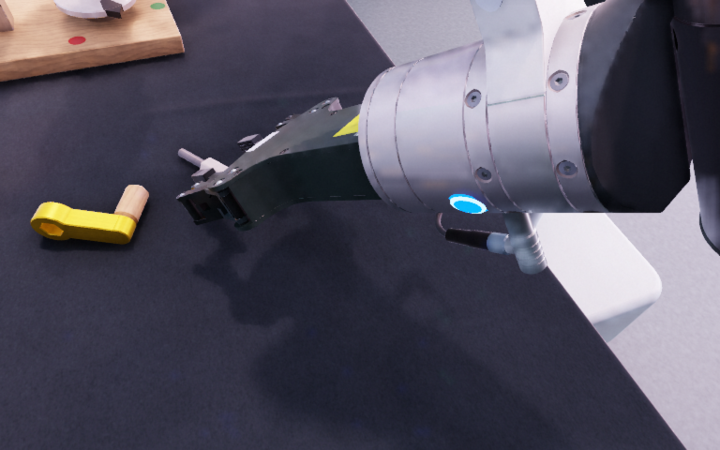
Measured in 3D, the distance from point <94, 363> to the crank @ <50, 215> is 9.0 cm.
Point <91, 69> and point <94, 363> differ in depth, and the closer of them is point <94, 363>.
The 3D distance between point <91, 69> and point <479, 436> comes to 39.8 cm.
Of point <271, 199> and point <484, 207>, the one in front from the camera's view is point <484, 207>.
